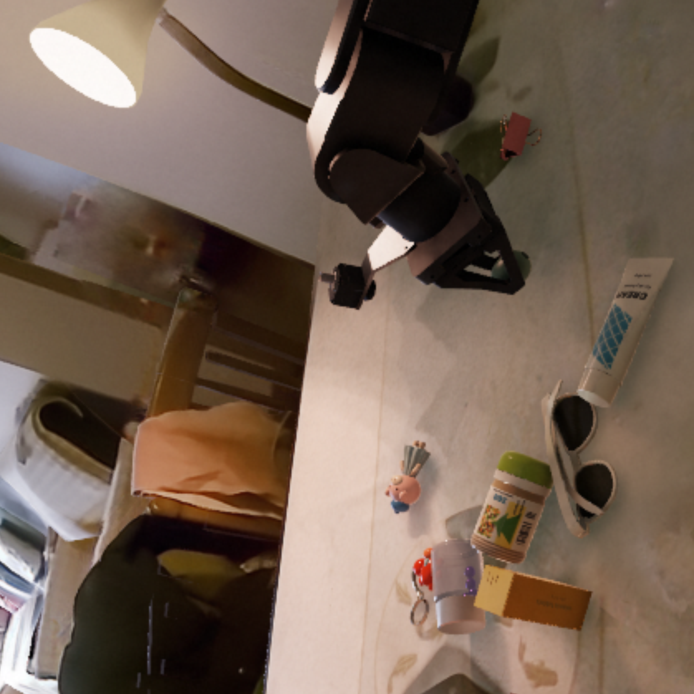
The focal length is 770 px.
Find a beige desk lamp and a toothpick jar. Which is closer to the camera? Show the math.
Beige desk lamp: at (101, 72), depth ≈ 73.4 cm
Toothpick jar: at (515, 525), depth ≈ 54.1 cm
Depths: 54.1 < 73.4
Closer: toothpick jar
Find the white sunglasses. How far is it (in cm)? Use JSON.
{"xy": [573, 416], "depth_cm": 55.5}
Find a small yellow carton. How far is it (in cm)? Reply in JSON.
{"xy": [497, 585], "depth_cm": 47.3}
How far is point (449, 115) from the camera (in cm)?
79.3
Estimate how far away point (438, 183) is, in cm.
50.6
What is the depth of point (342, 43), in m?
0.421
